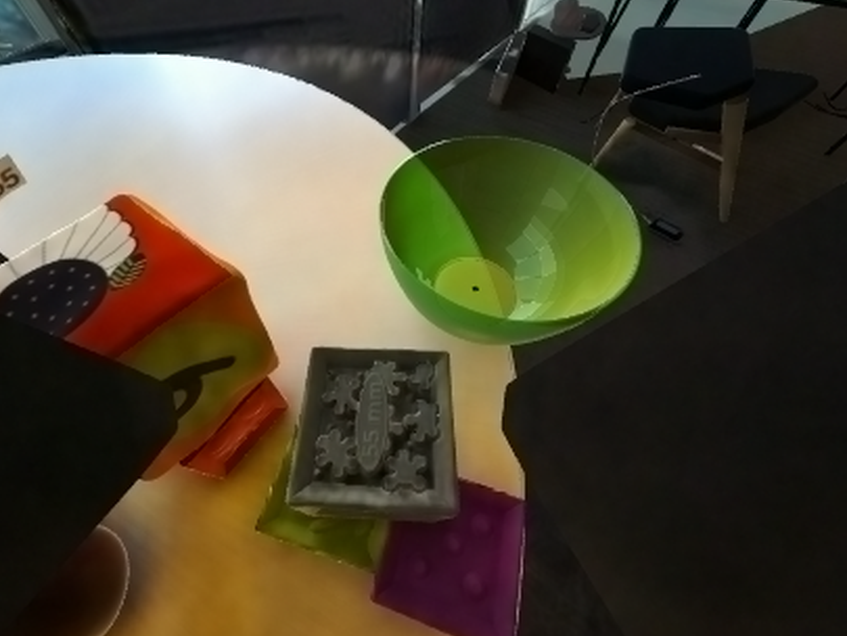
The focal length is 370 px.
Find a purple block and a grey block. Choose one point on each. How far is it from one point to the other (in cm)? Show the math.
Purple block: at (448, 574), depth ≈ 15.1 cm
Grey block: at (379, 446), depth ≈ 12.4 cm
Difference across the image ≈ 7.0 cm
Depth difference = 15.1 - 12.4 = 2.7 cm
Straight-line distance = √(difference across the image² + depth difference²) = √(7.0² + 2.7²) = 7.5 cm
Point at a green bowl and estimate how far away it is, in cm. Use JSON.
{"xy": [511, 254], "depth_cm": 29.7}
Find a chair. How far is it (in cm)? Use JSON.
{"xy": [636, 65], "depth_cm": 145.8}
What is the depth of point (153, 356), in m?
0.12
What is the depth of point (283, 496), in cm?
16.6
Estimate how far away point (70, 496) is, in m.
0.06
